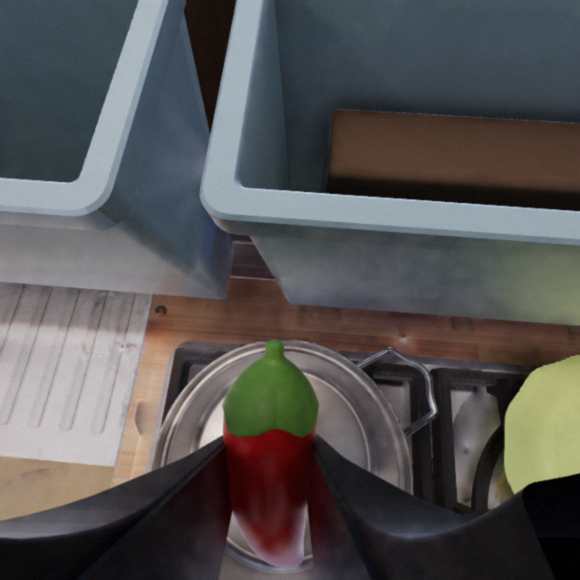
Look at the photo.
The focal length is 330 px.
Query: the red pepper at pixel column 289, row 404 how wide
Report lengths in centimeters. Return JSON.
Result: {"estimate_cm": 2.2}
